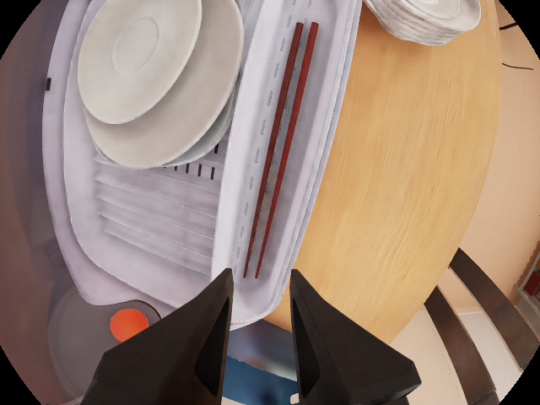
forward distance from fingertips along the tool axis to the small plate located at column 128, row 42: 9 centimetres
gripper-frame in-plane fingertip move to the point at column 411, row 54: right: 16 centimetres and up: 16 centimetres
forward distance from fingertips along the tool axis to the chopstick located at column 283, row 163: 9 centimetres
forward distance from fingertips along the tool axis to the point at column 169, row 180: 11 centimetres
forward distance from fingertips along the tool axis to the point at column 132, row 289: 6 centimetres
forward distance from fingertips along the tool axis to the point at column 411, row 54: 12 centimetres
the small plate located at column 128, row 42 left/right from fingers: left: 12 centimetres
